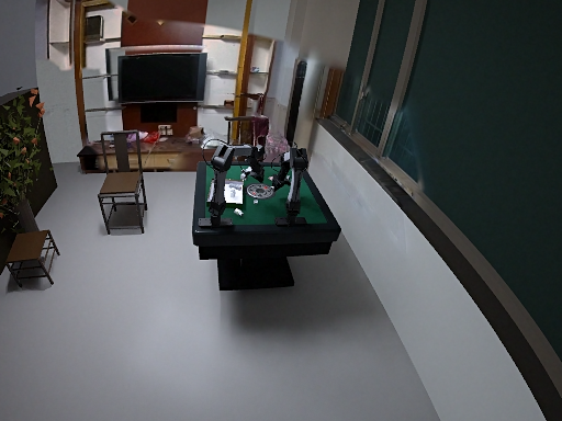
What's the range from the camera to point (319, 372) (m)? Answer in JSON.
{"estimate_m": 1.63}
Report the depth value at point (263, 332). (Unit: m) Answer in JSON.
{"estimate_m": 1.84}
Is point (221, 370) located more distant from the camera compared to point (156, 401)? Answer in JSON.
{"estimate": true}
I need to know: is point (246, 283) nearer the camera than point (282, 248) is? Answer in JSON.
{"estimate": false}
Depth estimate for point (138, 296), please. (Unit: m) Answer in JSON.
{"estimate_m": 1.88}
